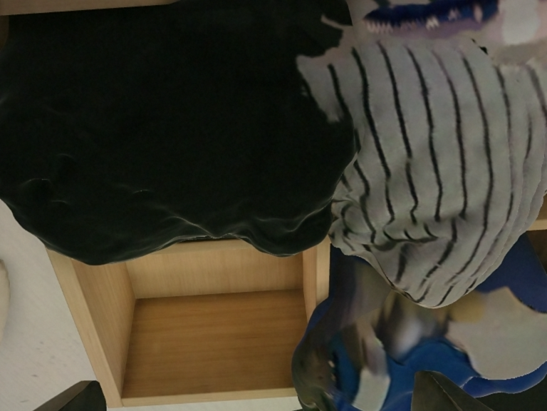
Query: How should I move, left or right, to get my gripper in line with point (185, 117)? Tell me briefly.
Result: It's left for point (185, 117).
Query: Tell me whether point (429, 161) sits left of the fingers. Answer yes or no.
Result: No.
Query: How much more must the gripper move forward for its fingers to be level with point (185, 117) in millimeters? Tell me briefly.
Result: Close to 27 mm.
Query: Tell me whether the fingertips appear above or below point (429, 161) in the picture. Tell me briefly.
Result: In the picture, the fingertips are below point (429, 161).
